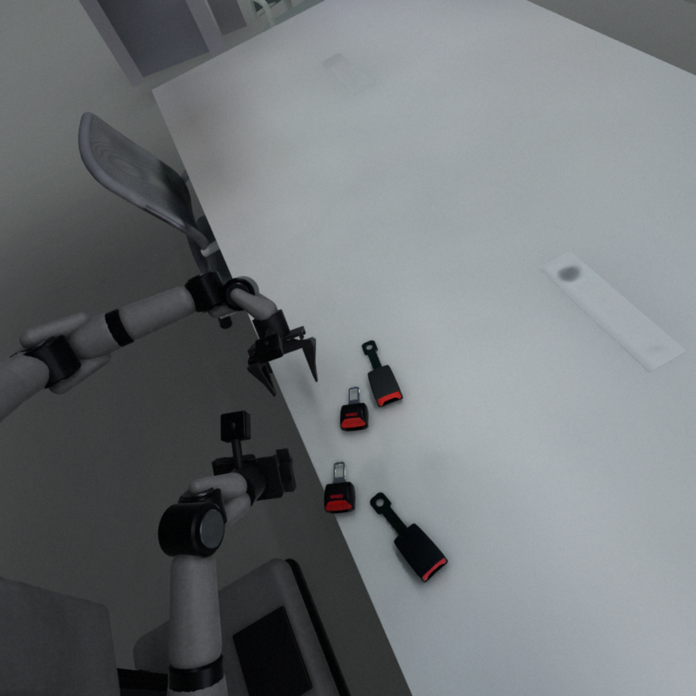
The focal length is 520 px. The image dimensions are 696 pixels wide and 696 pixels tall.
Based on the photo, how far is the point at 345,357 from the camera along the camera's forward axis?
1.068 meters

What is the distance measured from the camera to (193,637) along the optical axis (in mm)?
603

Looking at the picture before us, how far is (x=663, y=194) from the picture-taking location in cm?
108.3

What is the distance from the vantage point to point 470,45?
1.610 m

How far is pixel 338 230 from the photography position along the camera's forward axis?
4.246 feet

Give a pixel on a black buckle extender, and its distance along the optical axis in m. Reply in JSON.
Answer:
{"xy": [349, 419], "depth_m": 0.949}

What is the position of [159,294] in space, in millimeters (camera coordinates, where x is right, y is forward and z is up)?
(-328, 906, 93)

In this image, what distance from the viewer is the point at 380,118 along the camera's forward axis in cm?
151.9

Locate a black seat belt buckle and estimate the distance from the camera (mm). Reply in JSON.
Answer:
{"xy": [415, 547], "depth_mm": 792}

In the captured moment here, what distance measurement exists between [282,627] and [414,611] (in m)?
0.678

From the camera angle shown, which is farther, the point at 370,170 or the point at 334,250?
the point at 370,170

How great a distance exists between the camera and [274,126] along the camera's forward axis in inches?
65.15

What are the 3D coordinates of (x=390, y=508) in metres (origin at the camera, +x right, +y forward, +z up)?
(0.070, 0.861, -0.264)

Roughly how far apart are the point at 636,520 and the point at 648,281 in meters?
0.459

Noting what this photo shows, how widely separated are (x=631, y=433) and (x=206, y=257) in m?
1.250

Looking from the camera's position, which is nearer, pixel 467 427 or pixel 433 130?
pixel 467 427

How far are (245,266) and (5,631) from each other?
879mm

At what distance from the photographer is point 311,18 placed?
203.9cm

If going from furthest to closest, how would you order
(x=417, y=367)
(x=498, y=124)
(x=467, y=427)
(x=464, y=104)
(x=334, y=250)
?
(x=464, y=104) → (x=498, y=124) → (x=334, y=250) → (x=417, y=367) → (x=467, y=427)
